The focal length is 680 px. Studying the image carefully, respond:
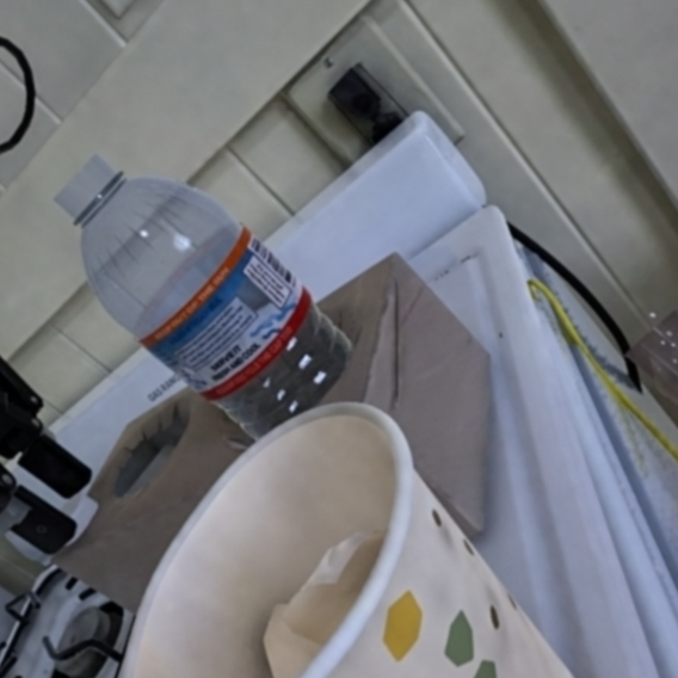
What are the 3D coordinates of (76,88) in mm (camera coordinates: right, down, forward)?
(-207, -195, 529)

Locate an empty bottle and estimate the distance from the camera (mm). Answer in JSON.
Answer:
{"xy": [195, 309], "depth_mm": 251}

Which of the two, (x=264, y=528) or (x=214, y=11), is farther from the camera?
(x=214, y=11)

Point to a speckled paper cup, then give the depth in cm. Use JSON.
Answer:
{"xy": [426, 664], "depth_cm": 13.0}

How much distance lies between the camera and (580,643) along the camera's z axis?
0.213 metres

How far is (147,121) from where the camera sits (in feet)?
1.730

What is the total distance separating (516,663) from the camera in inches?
5.95

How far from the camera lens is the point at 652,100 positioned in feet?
1.741

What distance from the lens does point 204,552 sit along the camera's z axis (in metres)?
0.186

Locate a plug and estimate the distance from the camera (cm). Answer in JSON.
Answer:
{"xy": [345, 92], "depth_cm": 51.2}

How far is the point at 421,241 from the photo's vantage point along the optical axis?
513mm

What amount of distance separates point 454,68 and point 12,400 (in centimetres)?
39.4

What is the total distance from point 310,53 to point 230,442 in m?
0.327

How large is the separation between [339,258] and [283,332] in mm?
271

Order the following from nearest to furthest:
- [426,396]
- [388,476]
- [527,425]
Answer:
[388,476] → [426,396] → [527,425]

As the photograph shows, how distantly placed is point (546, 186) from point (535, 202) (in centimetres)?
1.4

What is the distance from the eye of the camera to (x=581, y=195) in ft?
1.931

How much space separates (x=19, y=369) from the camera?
26.22 inches

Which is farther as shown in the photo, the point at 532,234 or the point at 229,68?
the point at 532,234

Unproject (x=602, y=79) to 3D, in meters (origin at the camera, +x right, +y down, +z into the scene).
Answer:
(0.182, -0.181, 0.522)
